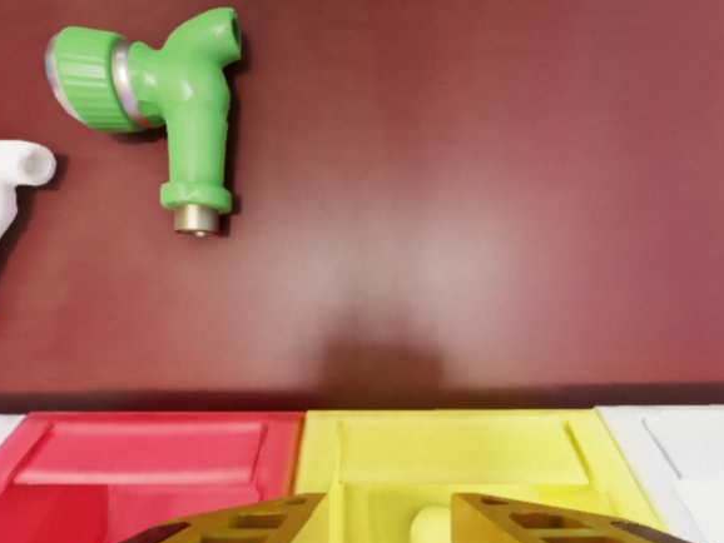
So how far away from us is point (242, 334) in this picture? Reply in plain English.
The camera depth at point (242, 334) is 177 mm.
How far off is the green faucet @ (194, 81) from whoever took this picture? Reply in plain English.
The camera sees the green faucet @ (194, 81) at a depth of 155 mm.
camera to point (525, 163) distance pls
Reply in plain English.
Point (525, 163) appears at a camera distance of 175 mm.
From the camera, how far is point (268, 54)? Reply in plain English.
From where the picture was taken, point (268, 54) is about 185 mm away.
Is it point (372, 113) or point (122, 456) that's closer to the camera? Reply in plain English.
In this photo, of point (372, 113) and point (122, 456), the one closer to the camera is point (122, 456).
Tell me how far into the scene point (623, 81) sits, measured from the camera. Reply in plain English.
Point (623, 81) is at a depth of 175 mm.
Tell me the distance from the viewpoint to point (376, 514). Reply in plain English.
The distance between the lens and point (376, 514) is 166 mm.
